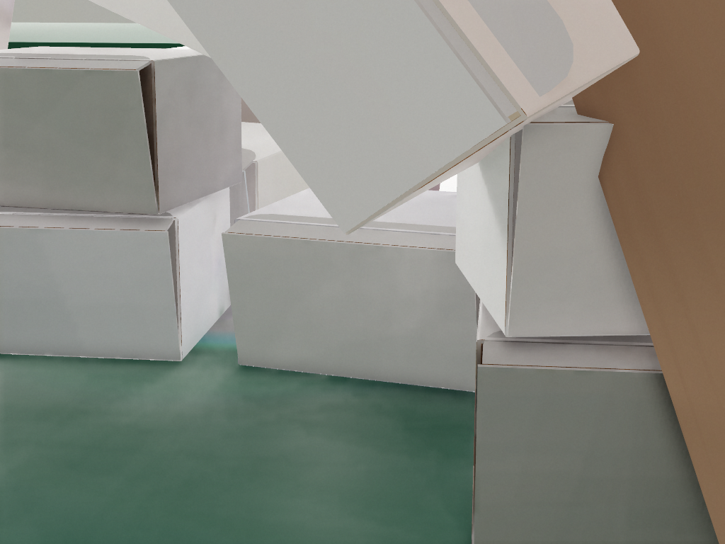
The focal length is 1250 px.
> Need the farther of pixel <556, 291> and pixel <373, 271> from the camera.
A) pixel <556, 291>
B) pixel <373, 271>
B
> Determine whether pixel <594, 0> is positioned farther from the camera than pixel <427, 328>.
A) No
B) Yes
A
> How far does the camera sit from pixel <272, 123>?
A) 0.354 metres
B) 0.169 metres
A
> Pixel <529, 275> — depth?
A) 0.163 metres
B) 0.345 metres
B
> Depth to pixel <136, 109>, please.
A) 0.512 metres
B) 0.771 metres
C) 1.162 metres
A
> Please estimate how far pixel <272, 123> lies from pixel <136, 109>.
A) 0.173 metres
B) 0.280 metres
A
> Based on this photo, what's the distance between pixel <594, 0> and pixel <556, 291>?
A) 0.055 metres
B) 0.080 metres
B
